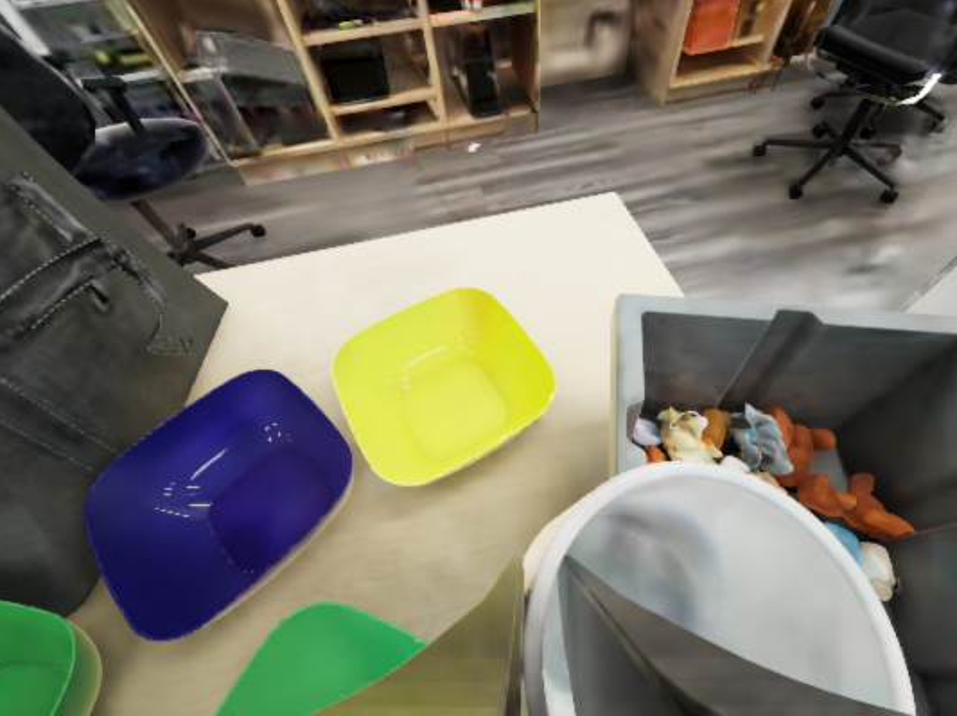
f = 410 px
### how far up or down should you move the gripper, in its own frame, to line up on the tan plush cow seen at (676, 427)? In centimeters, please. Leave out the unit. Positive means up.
-12.3

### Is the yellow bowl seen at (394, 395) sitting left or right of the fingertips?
left

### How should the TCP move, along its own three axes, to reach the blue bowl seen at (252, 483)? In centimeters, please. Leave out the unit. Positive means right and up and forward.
[-28.3, -22.0, 25.9]

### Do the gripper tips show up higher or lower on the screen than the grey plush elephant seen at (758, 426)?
lower

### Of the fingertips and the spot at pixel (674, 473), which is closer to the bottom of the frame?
the fingertips

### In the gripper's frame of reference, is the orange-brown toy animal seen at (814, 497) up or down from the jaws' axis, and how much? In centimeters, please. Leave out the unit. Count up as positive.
-17.0

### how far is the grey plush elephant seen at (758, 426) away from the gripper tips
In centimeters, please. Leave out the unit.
33.9

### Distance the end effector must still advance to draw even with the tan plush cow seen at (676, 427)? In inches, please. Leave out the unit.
8.9

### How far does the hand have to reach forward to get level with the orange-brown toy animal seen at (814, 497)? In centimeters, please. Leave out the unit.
19.0

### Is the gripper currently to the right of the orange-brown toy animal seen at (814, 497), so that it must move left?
no

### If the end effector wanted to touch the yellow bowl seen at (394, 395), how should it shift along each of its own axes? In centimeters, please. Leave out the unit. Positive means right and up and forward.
[-14.5, -16.0, 33.8]

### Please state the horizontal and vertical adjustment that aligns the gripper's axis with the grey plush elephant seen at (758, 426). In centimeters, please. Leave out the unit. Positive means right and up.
[21.5, -12.4]

